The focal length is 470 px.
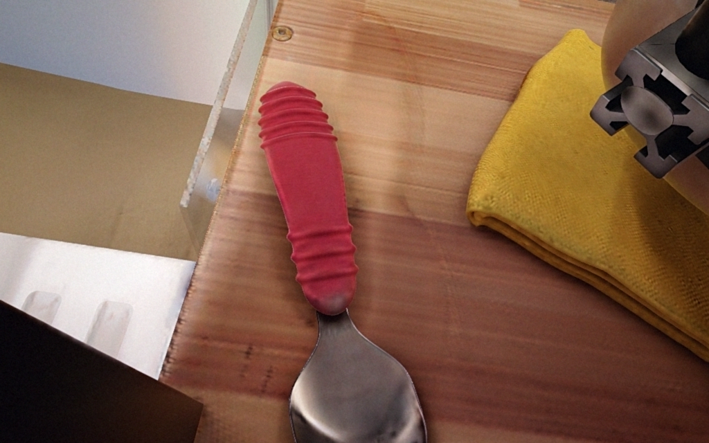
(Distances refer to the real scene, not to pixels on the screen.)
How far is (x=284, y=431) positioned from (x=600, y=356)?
0.091 m

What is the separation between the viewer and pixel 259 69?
0.572 ft

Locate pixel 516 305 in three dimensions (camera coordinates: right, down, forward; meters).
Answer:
(0.048, 0.025, 0.141)

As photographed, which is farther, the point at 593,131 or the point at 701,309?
the point at 593,131

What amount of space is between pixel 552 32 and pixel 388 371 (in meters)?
0.167

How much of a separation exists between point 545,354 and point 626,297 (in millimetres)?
32

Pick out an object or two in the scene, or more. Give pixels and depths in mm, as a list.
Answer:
- spoon (309, 181): 135 mm

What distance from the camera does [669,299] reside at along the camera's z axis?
13.6 centimetres

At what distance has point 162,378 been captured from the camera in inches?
4.68

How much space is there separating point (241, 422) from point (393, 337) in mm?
45

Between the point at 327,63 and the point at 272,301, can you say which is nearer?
the point at 272,301

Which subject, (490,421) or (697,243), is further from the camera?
(697,243)

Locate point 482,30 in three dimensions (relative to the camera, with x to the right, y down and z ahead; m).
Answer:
(0.055, -0.082, 0.202)

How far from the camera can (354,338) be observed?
0.418 feet

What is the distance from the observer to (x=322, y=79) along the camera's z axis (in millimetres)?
176

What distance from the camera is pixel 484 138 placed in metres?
0.172

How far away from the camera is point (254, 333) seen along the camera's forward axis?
12.7cm

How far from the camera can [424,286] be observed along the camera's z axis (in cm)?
14.1
